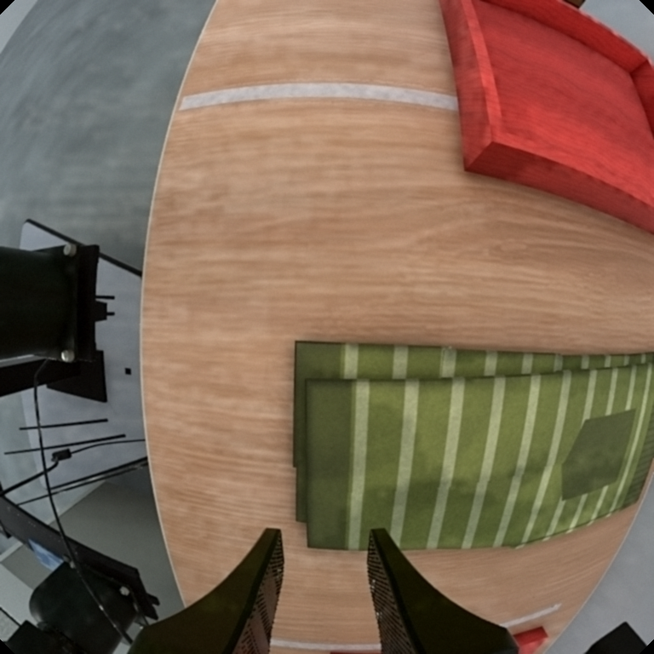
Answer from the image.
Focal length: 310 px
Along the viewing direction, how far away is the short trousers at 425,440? roughly 15.6 cm
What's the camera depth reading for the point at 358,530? roughly 16.1 cm
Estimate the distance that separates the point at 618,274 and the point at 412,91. roughly 19.4 cm
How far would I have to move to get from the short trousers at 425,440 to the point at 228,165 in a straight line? roughly 19.2 cm
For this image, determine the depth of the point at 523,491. roughly 15.6 cm
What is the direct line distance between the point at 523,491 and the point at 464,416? roughly 8.0 cm
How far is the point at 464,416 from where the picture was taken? roughly 15.5 cm
